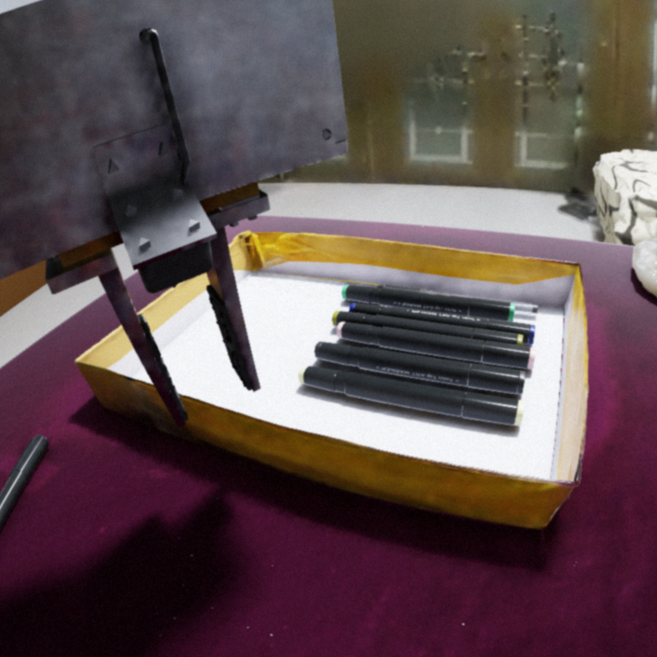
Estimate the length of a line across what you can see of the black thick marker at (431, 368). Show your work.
Real span ≈ 12.1 cm
Edge pixels: (348, 356), (524, 383)
Span in the image = √((524 − 348)² + (383 − 356)²) = 178 px
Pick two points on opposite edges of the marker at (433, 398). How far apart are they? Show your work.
Real span ≈ 12.1 cm
Edge pixels: (334, 382), (522, 414)
Span in the image = √((522 − 334)² + (414 − 382)²) = 191 px
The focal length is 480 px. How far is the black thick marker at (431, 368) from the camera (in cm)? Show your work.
Distance from the camera = focal length × real span / span in the image = 480 × 12.1 / 178 = 32.6 cm
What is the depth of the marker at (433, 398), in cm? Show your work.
Distance from the camera = focal length × real span / span in the image = 480 × 12.1 / 191 = 30.4 cm
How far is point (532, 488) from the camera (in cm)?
19.5
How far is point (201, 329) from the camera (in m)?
0.398
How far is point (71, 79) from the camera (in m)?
0.121
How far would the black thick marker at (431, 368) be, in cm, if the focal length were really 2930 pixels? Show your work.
Distance from the camera = focal length × real span / span in the image = 2930 × 12.1 / 178 = 199.2 cm
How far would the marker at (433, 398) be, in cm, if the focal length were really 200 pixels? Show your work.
Distance from the camera = focal length × real span / span in the image = 200 × 12.1 / 191 = 12.7 cm
